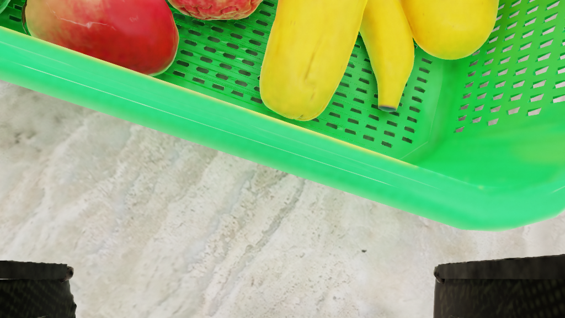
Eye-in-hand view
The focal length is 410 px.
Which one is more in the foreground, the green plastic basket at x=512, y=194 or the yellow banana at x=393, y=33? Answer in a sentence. The closer one is the green plastic basket.
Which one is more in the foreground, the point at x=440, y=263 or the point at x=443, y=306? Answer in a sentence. The closer one is the point at x=443, y=306.
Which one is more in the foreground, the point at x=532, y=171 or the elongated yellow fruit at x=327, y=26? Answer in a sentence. The closer one is the point at x=532, y=171.
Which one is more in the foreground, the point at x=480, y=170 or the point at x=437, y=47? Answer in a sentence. The closer one is the point at x=480, y=170.
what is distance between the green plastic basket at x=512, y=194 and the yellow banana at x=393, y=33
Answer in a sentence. It's about 0.118 metres.
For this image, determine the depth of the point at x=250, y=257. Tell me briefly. Roughly 0.232 metres from the viewpoint.
